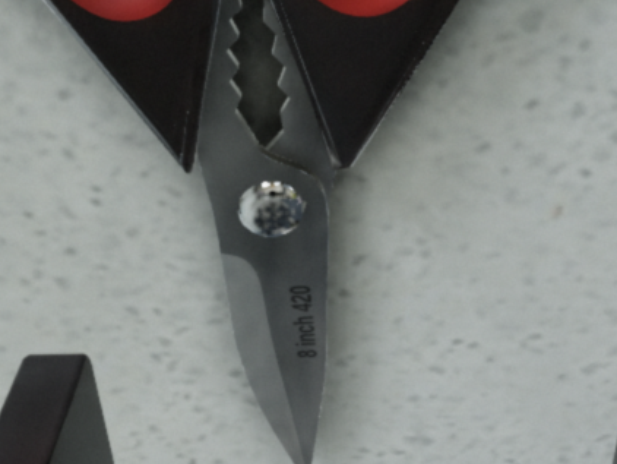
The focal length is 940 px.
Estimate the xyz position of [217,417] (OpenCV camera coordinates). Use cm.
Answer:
(-2.3, 4.7, 24.2)

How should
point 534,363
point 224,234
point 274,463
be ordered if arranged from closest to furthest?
point 224,234
point 534,363
point 274,463

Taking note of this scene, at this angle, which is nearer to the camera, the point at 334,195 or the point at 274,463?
the point at 334,195

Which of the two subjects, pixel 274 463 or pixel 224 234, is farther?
pixel 274 463

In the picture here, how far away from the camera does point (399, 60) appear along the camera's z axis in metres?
0.150

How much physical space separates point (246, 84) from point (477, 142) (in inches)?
1.80

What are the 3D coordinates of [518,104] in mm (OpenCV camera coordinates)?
(39, -24, 173)

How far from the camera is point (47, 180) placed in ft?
0.620

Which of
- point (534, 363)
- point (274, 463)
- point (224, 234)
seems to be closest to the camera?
point (224, 234)

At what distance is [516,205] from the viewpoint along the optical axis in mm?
190

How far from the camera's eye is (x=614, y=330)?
0.708ft

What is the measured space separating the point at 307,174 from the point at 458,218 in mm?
38

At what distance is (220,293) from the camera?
210 millimetres

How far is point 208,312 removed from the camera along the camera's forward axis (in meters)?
0.214

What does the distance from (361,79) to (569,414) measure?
0.126 m

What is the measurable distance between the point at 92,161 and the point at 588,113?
9.6 cm

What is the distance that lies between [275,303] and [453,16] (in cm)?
7.2

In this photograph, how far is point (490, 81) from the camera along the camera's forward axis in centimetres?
17.0

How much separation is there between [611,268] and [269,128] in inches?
3.24

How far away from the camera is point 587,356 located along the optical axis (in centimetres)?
22.2

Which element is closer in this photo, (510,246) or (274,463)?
(510,246)

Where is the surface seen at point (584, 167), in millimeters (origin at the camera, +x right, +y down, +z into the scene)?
(55, -13, 183)

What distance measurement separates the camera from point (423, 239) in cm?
19.7
